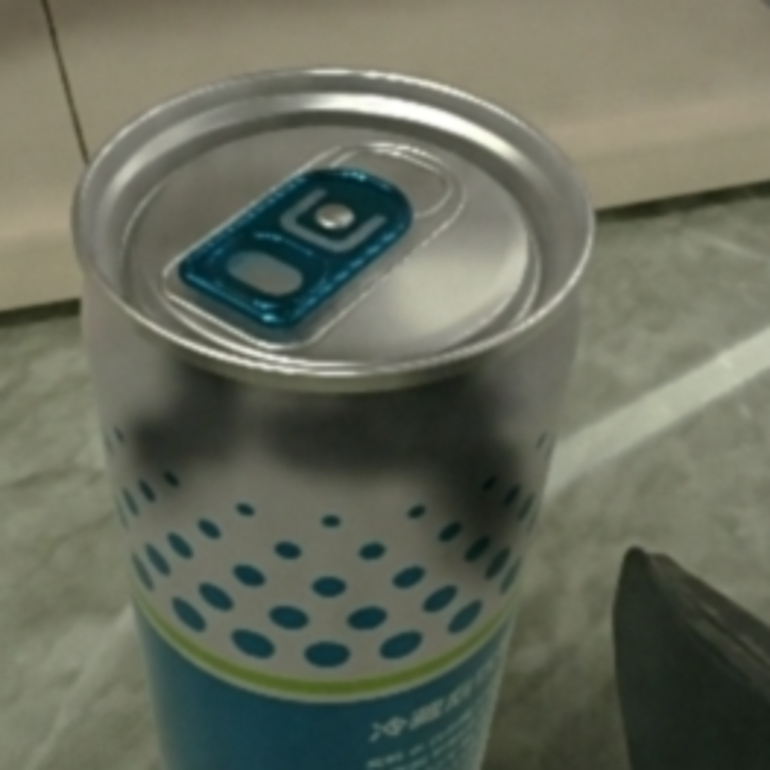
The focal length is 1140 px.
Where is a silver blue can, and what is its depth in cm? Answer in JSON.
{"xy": [282, 513], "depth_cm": 10.9}
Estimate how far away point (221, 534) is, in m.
0.114
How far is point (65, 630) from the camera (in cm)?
23.6
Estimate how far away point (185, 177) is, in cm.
12.3
